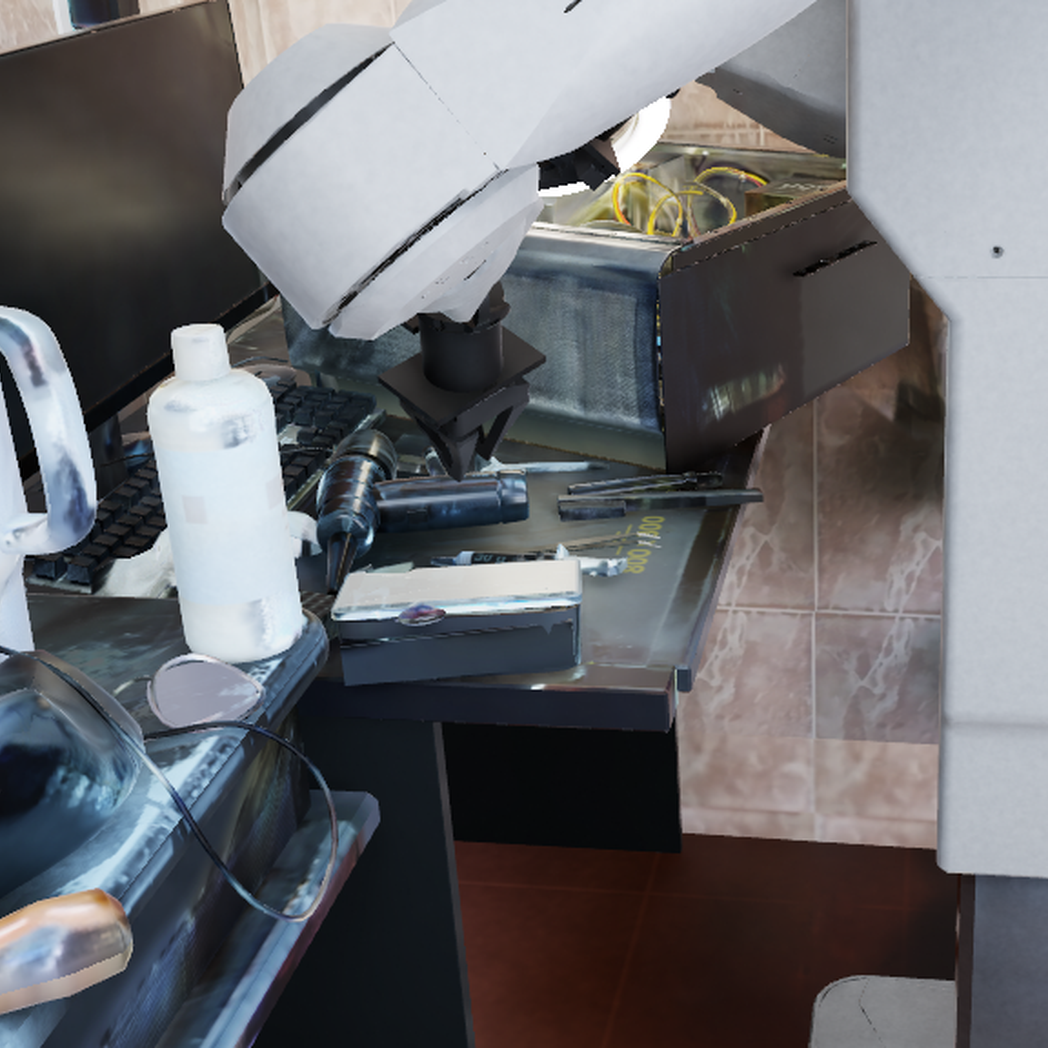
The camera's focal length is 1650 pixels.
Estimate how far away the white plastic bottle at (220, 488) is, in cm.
96.7
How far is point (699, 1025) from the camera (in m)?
1.890
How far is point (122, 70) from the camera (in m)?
1.314
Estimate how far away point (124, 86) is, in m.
1.316
